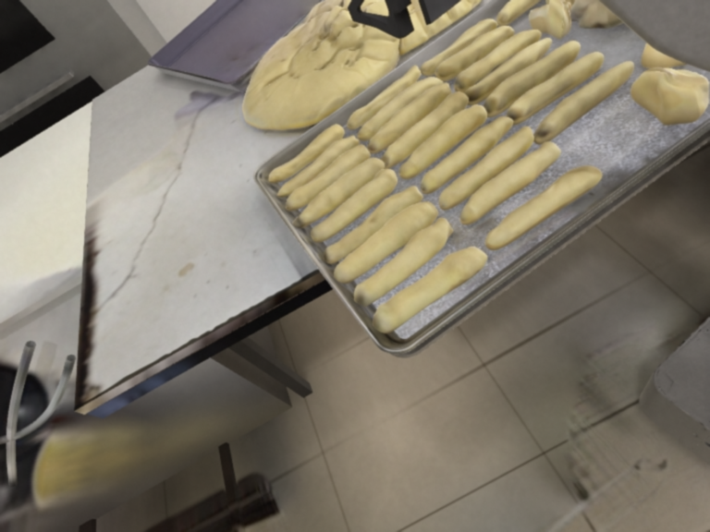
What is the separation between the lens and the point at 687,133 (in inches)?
18.94

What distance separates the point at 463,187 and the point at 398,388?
1045mm

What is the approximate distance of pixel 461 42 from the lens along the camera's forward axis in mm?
703

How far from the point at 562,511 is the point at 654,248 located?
868 millimetres

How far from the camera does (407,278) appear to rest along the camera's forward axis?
509 millimetres

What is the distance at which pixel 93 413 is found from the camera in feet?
2.103

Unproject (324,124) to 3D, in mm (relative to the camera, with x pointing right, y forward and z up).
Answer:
(-52, 729, 244)

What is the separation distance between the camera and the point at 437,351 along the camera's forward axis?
145.6 centimetres

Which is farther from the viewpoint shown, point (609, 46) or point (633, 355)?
point (633, 355)

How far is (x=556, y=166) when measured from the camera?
20.53 inches

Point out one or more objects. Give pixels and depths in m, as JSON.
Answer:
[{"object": "dough strip", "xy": [520, 215], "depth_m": 0.467}]

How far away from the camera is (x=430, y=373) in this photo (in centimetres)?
142.3

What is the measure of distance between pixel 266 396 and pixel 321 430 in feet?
0.730

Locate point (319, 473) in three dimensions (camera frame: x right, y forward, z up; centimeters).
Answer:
(-11.5, 137.3, -67.1)

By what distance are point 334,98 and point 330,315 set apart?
1061mm

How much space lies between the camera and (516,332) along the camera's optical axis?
1.395 meters

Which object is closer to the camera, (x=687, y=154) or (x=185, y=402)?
(x=687, y=154)

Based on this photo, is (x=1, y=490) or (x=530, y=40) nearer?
(x=530, y=40)
